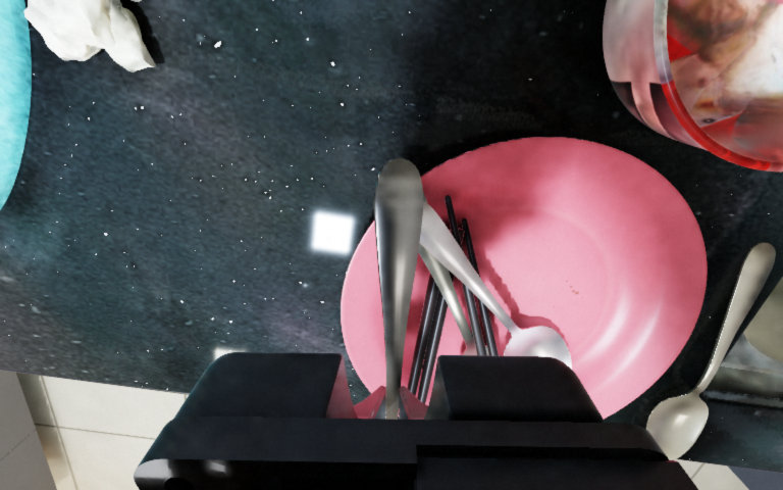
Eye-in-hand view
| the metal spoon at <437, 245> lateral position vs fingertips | Right by 2.4 centimeters. |
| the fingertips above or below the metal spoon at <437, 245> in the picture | Below. |
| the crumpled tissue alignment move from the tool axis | Left by 13.0 centimeters, up by 15.1 centimeters. |
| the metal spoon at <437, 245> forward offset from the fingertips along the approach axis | 5.4 centimeters. |
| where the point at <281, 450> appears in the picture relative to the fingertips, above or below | Below. |
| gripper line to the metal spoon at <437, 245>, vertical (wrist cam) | Up by 5.0 centimeters. |
